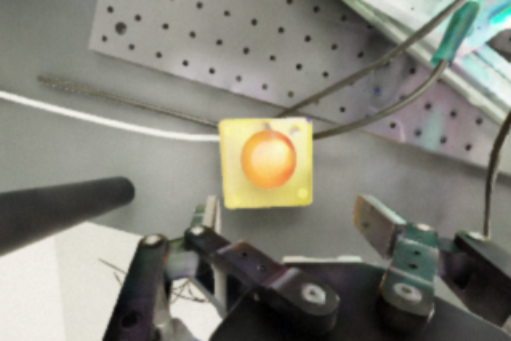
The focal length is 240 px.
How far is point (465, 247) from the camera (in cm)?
10.1
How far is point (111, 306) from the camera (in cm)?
107.5
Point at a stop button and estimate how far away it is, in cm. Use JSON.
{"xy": [249, 170], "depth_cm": 16.1}
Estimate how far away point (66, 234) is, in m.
1.04
